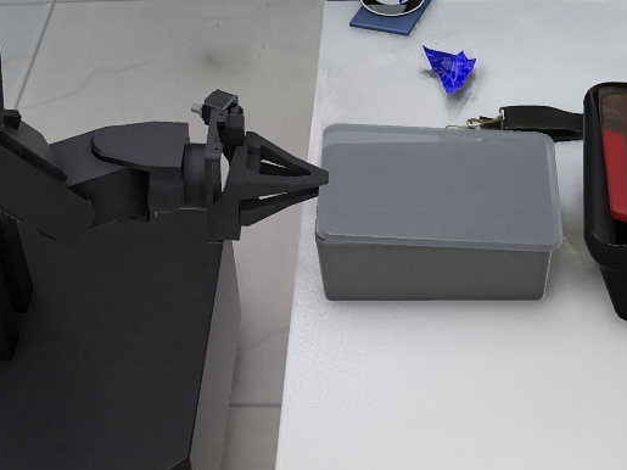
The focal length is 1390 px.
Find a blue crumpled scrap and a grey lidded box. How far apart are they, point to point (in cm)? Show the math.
Blue crumpled scrap: pixel (453, 65), depth ≈ 145.1 cm
Grey lidded box: pixel (399, 178), depth ≈ 118.2 cm
Difference in the image plane ≈ 16.8 cm
Depth difference = 145.1 - 118.2 = 26.9 cm
Distance = sqrt(difference in the image plane^2 + depth difference^2) = sqrt(16.8^2 + 26.9^2) = 31.7 cm
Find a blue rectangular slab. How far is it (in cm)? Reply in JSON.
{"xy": [378, 23], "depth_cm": 151.8}
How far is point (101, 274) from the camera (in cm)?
198.5
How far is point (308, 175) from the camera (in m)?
1.18
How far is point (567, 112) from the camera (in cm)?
137.4
